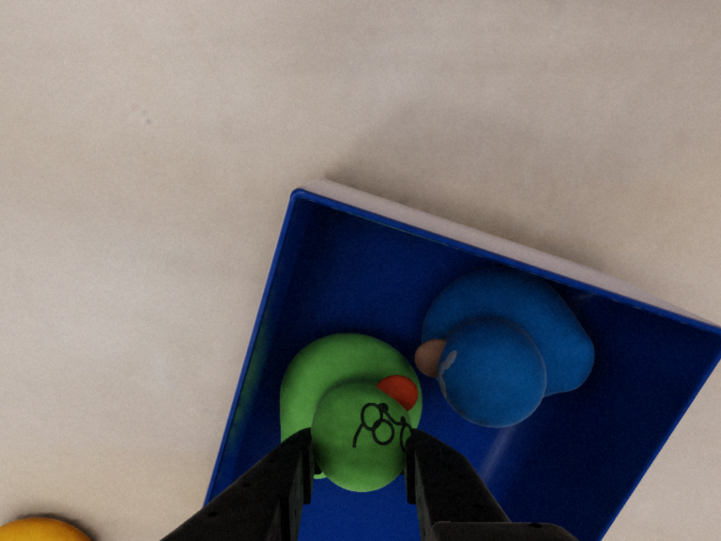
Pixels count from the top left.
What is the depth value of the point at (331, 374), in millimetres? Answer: about 118 millimetres
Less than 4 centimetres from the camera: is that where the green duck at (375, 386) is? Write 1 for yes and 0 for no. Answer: 0
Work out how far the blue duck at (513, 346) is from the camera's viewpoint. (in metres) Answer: about 0.100 metres
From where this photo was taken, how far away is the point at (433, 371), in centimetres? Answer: about 11.2 centimetres
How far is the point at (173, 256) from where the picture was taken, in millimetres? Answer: about 133 millimetres
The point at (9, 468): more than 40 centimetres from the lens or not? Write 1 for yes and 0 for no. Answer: 0
